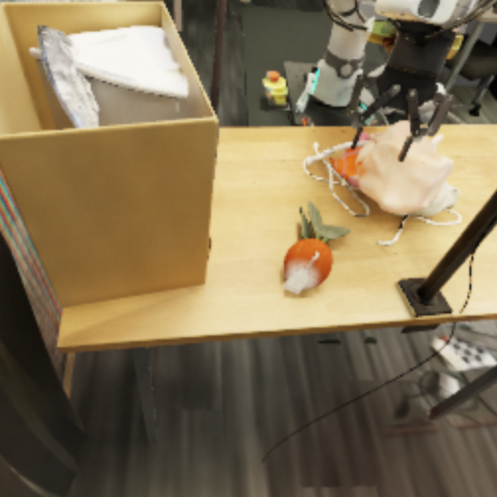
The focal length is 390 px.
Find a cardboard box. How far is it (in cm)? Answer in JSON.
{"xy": [125, 235], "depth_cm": 55.5}
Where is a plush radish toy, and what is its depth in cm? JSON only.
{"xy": [314, 259], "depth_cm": 63.5}
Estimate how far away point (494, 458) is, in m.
1.38
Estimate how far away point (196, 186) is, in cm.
51.6
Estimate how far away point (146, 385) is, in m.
0.93
